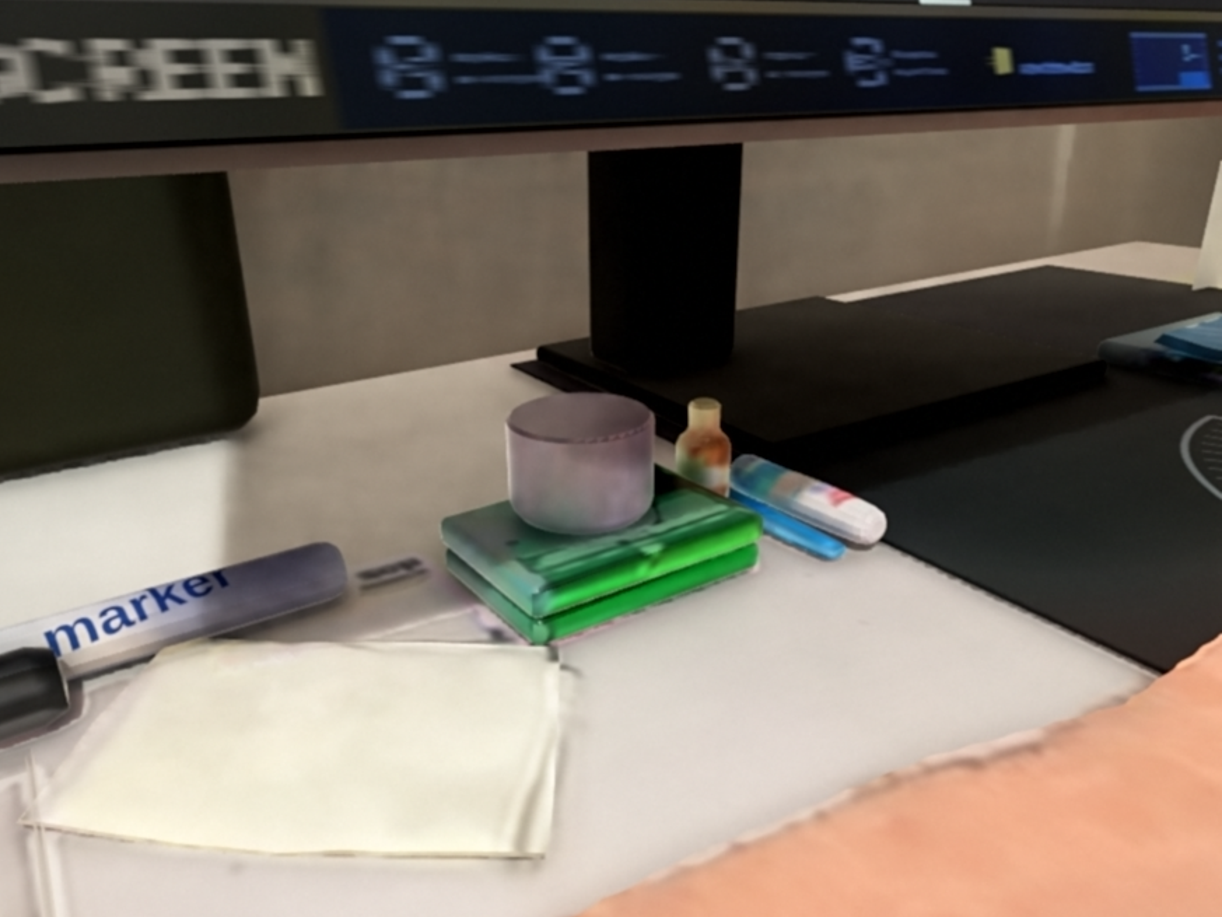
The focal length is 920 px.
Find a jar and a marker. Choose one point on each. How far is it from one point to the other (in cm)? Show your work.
Jar: pixel (594, 452), depth ≈ 25.5 cm
Marker: pixel (158, 623), depth ≈ 24.8 cm
Gap across the image ≈ 12.6 cm
Depth gap = 25.5 - 24.8 = 0.7 cm
Distance = √(gap across the image² + depth gap²) = √(12.6² + 0.7²) = 12.6 cm
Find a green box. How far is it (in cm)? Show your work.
Pixel: (722, 535)
Edge pixels: (468, 587), (751, 508)
Size in pixels = √((751 - 468)² + (587 - 508)²) = 294 px
Actual size ≈ 8.9 cm
Depth = focal length × actual size / size in pixels = 920 × 8.9 / 294 = 27.9 cm
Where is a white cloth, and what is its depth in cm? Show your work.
Pixel: (234, 710)
Edge pixels: (77, 744), (554, 753)
Size in pixels = √((554 - 77)² + (753 - 744)²) = 477 px
Actual size ≈ 11.0 cm
Depth = focal length × actual size / size in pixels = 920 × 11.0 / 477 = 21.2 cm
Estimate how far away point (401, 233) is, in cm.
52.6
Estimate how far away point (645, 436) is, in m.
0.263
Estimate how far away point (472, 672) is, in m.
0.236
